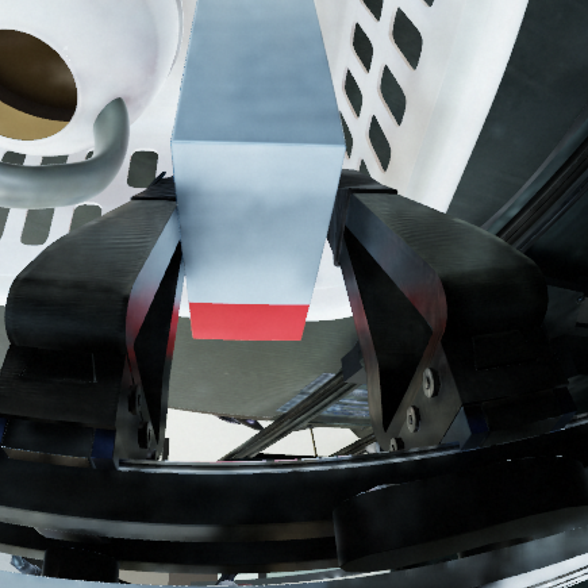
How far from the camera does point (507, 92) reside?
275 mm

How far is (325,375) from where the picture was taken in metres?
0.58

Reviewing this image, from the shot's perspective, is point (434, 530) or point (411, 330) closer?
point (434, 530)

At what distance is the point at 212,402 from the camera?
62.4 centimetres

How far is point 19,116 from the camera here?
229 millimetres

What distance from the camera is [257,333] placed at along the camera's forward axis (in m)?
0.16

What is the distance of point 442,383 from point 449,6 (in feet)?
0.37

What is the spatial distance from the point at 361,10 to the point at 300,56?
11.0cm

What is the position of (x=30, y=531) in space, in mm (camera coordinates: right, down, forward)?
(-43, 44, 76)

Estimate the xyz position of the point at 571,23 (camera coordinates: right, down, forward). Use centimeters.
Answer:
(16.4, -14.1, 23.7)

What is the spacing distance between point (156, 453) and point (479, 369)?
0.193ft

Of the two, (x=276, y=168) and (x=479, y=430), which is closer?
(x=479, y=430)

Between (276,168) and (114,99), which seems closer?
(276,168)

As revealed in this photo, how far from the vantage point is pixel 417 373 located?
91 millimetres

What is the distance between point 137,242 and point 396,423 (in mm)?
62

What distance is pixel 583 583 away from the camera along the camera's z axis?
46.5 cm

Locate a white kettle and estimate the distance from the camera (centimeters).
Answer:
(30, 60), 21.8 centimeters

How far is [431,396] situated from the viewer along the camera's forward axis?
3.22 inches
